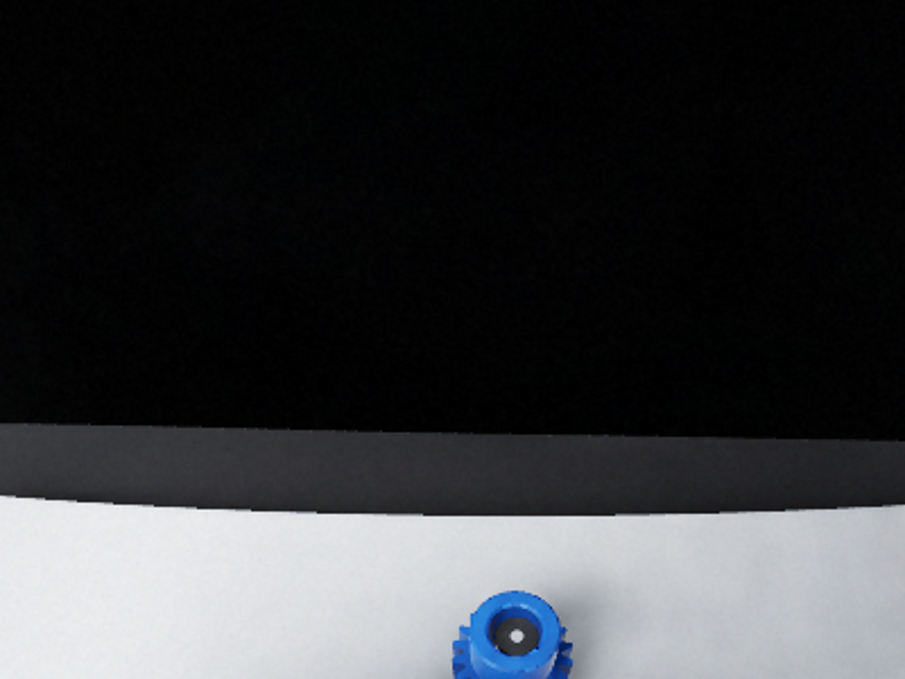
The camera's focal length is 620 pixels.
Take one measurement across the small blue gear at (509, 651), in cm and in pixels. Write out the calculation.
Physical size ≈ 2.1 cm
Edges: (459, 637), (570, 668)
Apparent size = √((570 − 459)² + (668 − 637)²) = 115 px
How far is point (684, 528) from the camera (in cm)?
13.7
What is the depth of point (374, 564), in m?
0.131
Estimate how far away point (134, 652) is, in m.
0.114
